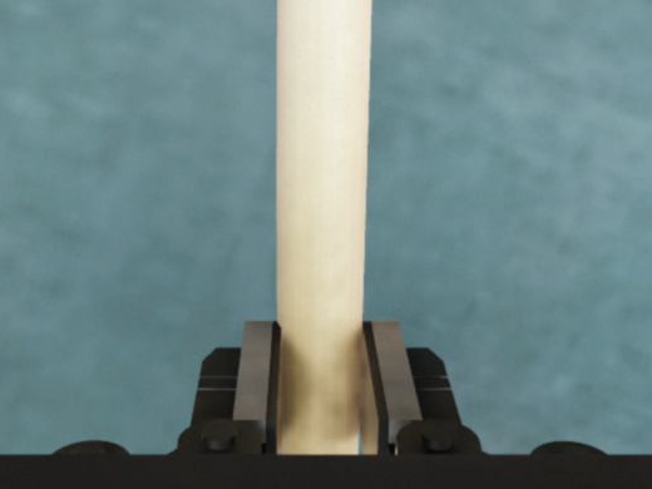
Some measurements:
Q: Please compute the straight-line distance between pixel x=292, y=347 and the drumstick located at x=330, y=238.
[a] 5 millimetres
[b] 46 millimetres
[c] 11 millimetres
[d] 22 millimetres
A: d
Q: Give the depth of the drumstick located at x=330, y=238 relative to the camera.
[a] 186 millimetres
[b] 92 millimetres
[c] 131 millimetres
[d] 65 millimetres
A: a
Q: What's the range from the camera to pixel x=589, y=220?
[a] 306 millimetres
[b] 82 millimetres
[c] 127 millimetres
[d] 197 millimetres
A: a
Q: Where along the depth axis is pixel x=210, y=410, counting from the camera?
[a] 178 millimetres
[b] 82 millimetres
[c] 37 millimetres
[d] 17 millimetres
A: a
